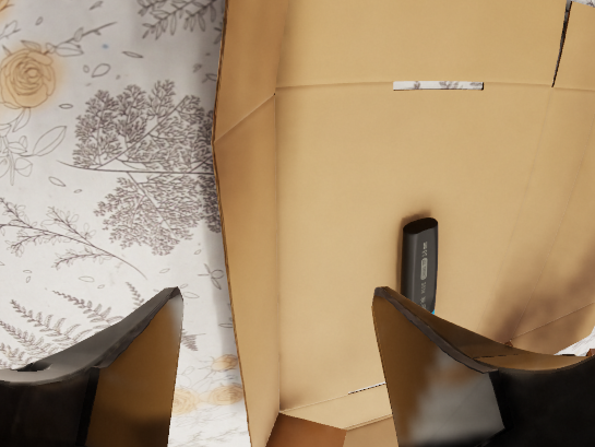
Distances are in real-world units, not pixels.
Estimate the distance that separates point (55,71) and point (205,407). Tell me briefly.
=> roughly 25.5 centimeters
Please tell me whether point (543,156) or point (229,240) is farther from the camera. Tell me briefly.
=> Point (543,156), by depth.
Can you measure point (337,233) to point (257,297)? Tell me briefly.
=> That's roughly 6.1 centimeters.
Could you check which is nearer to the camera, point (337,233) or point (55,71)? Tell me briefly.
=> Pretty sure it's point (55,71).
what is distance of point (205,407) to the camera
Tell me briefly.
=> Somewhere near 30.0 centimeters.
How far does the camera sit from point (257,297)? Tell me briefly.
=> 21.2 centimeters.
